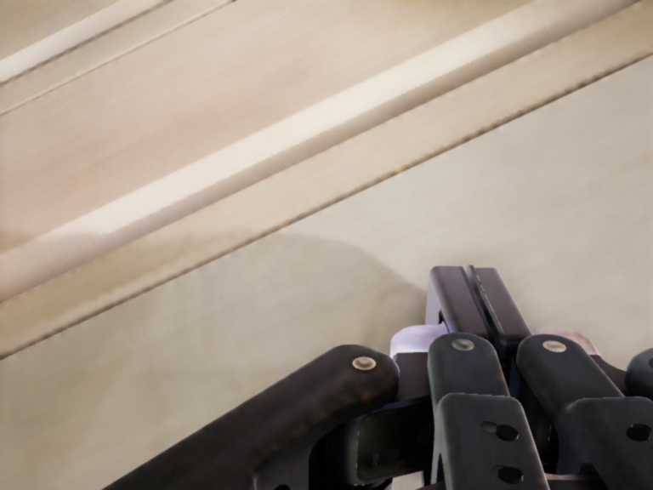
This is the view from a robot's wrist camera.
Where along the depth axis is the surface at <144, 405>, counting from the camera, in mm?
196
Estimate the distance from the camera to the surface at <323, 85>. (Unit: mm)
258
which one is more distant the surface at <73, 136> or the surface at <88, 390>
surface at <73, 136>
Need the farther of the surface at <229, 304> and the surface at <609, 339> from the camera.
surface at <229, 304>
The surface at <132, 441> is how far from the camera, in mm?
190
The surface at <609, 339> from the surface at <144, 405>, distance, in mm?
122
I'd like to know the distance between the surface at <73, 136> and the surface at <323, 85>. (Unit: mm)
110
